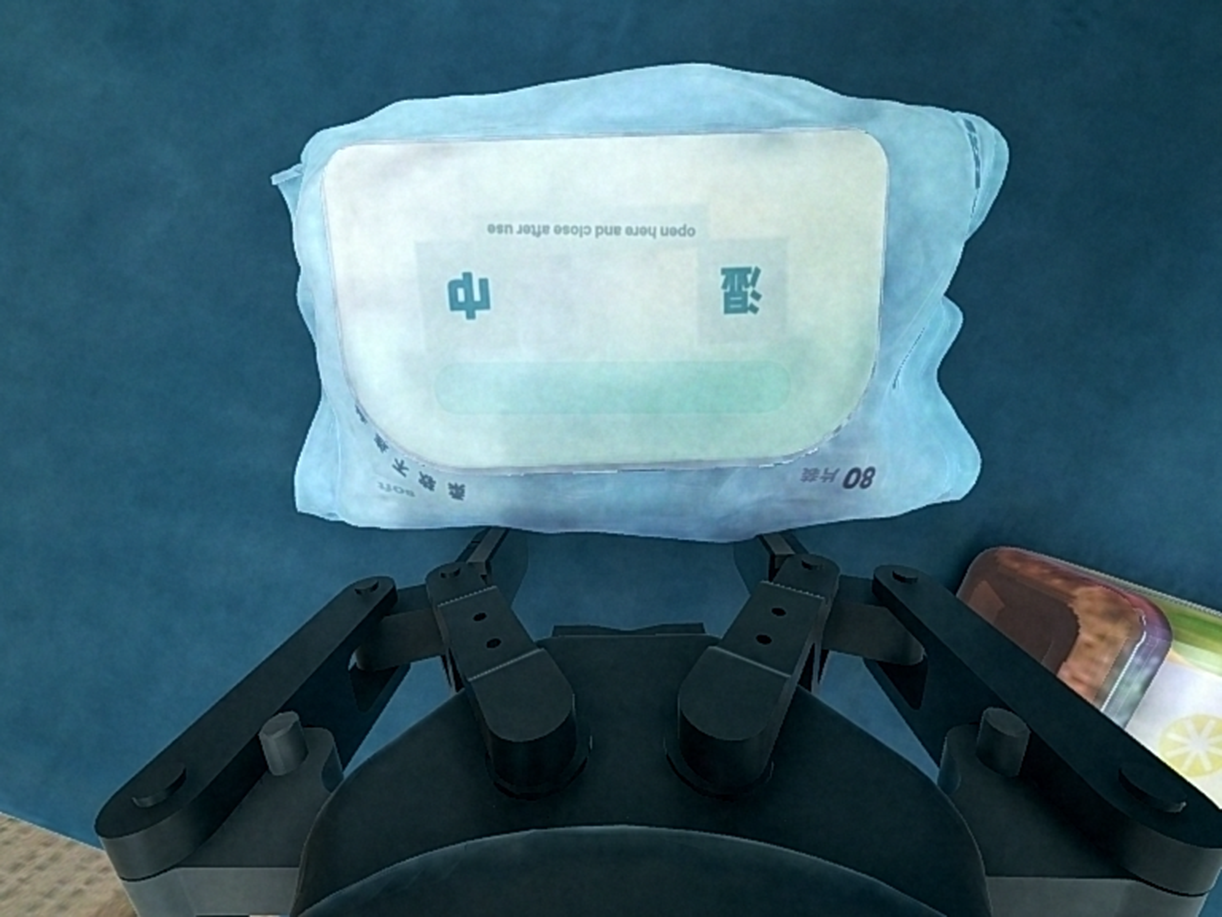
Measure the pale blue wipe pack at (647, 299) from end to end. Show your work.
Real size ~ 16.6 cm
Edges: (297, 285), (962, 313)
Size in pixels = sqrt((962 - 297)**2 + (313 - 285)**2) = 666 px
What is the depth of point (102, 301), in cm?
16.7
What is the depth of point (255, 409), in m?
0.171
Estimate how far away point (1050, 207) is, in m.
0.150
